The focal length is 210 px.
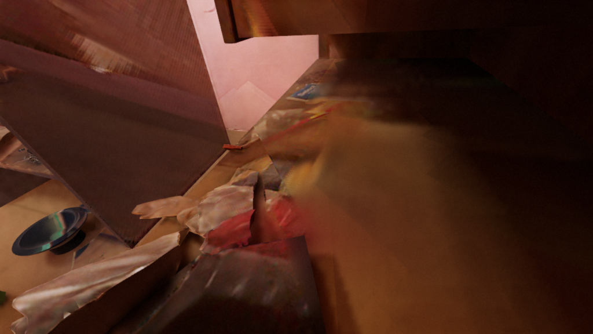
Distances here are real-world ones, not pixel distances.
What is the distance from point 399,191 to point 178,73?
854 millimetres

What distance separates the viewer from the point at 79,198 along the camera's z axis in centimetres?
53.6

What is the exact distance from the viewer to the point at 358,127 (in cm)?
33.1

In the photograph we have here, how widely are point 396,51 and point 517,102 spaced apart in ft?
1.308

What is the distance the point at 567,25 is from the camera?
12.29 inches

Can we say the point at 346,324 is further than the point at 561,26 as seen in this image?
No

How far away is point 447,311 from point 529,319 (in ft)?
0.151

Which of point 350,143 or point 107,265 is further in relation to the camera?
point 350,143

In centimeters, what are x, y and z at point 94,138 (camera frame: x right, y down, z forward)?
(-52.3, -7.4, 54.4)

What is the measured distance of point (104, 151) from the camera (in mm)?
570

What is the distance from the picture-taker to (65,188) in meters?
0.949

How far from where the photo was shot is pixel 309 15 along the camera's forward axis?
0.240m

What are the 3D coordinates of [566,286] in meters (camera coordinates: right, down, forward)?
(0.179, 0.079, 0.140)

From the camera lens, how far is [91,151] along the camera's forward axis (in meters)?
0.541

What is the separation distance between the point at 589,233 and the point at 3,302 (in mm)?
1142

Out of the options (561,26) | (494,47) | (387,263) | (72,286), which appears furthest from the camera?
(494,47)

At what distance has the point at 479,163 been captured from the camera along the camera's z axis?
0.244m
